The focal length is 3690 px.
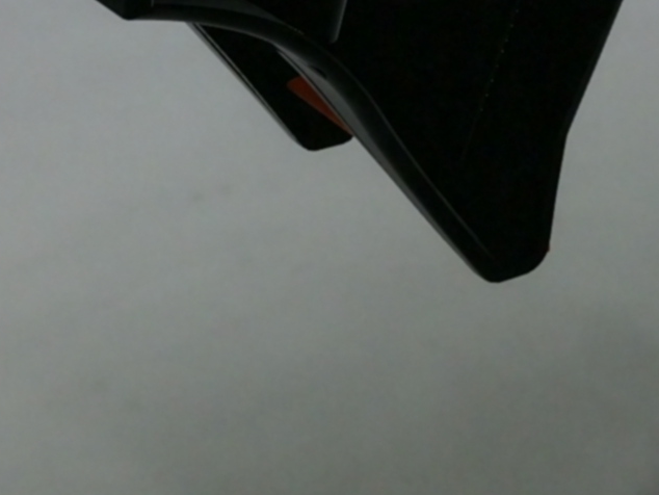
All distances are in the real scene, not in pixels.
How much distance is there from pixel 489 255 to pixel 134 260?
16.4 cm

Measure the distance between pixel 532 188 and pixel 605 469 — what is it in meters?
0.148

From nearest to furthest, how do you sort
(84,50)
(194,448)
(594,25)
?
(594,25), (194,448), (84,50)

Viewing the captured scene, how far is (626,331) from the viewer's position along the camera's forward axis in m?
0.815

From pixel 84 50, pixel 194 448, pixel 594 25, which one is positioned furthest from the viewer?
pixel 84 50

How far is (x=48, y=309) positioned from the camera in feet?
2.625

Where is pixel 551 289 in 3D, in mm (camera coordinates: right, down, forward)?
(49, 9, 819)

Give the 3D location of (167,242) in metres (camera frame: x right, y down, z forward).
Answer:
(-0.036, -0.001, 0.813)

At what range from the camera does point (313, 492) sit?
784 millimetres

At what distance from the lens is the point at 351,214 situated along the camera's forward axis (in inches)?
32.39

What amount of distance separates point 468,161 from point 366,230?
172 millimetres

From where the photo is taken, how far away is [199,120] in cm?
83.1

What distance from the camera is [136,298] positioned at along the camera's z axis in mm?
804

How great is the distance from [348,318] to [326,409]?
2.4cm

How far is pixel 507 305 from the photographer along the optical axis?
0.815 meters

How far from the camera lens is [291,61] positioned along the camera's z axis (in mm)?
626

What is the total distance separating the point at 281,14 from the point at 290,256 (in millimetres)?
216

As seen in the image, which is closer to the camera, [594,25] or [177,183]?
[594,25]

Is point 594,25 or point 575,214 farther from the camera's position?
point 575,214

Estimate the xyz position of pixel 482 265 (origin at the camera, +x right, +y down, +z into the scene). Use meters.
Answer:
(0.027, 0.003, 0.662)

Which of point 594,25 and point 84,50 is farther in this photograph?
point 84,50

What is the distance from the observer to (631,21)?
86.1 cm

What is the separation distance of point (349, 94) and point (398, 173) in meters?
0.028
